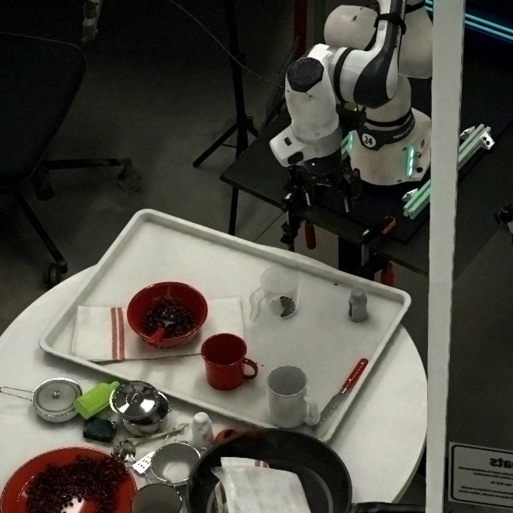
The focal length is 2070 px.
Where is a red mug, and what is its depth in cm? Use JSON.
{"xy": [217, 359], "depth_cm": 415.2}
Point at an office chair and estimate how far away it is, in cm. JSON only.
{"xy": [34, 116], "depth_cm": 520.7}
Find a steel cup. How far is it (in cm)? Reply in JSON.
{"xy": [157, 505], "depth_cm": 391.1}
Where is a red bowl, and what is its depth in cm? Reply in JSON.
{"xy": [142, 300], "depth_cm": 422.2}
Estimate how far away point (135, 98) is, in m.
5.845
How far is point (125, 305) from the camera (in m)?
4.278
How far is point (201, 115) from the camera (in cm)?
578.7
